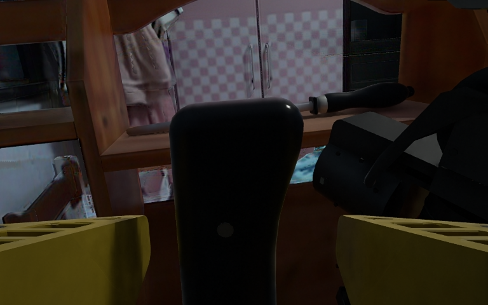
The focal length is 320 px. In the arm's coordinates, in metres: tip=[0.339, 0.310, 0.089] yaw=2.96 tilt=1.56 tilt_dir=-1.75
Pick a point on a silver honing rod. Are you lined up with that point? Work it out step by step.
Silver honing rod: at (378, 100)
Spot straight below the gripper: below the image
Error right in the image ≈ 0.143 m
Error up in the image ≈ 0.261 m
Image right, in the arm's axes = (cos(yaw), sin(yaw)) = (cos(2.96), sin(2.96)) = (-0.984, 0.181)
Image up, in the arm's axes = (-sin(yaw), cos(yaw)) = (-0.181, -0.984)
Move = error right * image right + error up * image up = 0.143 * (-0.984, 0.181) + 0.261 * (-0.181, -0.984) = (-0.188, -0.231) m
Target = tip + move = (0.339, 0.310) + (-0.188, -0.231) = (0.151, 0.079) m
Length of the move = sqrt((-0.188)^2 + (-0.231)^2) = 0.298 m
Lined up (within 0.02 m)? 0.298 >= 0.02, so no
